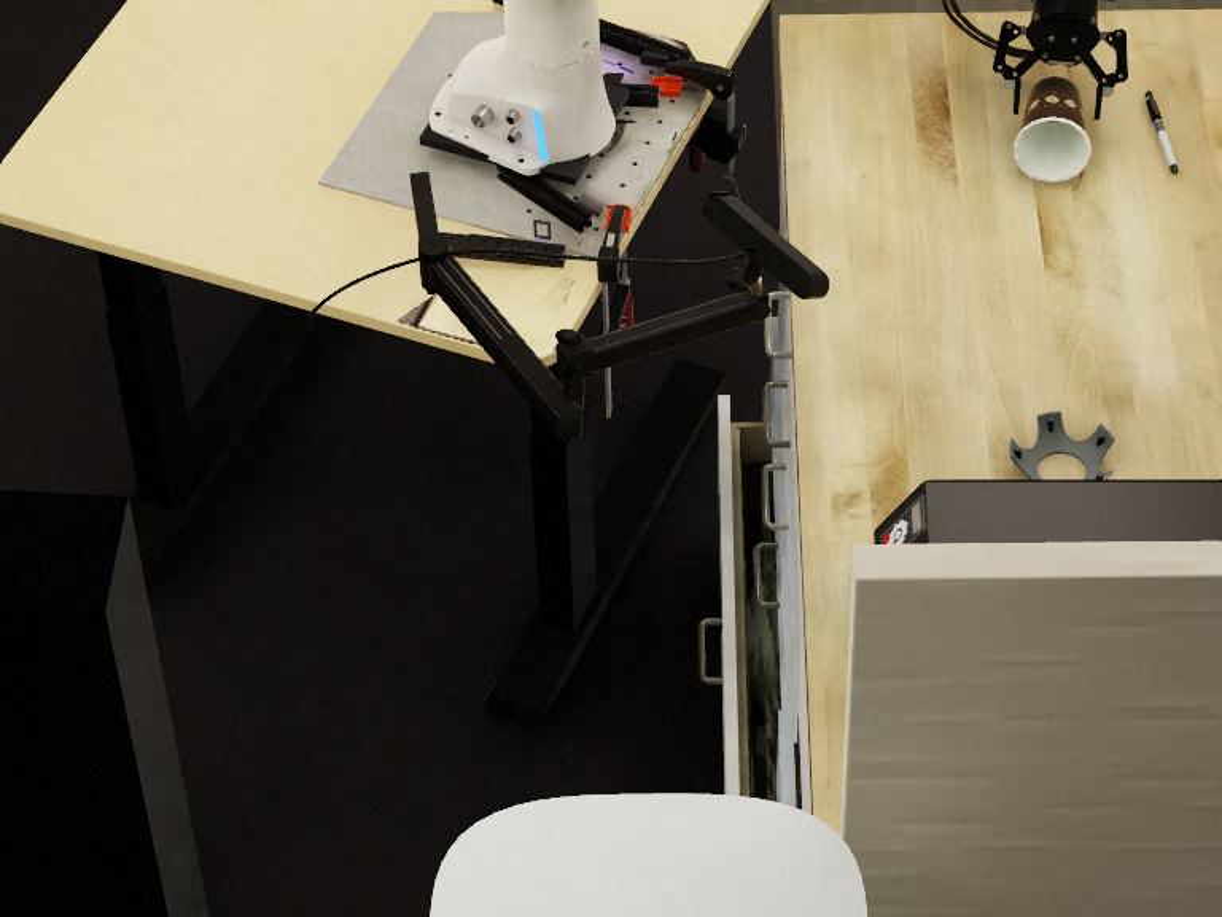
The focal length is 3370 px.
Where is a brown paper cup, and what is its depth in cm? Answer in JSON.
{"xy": [1050, 137], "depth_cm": 387.7}
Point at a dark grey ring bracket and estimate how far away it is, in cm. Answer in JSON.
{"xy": [1097, 451], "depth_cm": 353.1}
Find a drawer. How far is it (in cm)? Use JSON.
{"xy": [729, 449], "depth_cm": 441.7}
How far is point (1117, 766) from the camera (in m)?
2.27
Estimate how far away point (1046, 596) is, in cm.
213.8
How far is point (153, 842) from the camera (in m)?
3.85
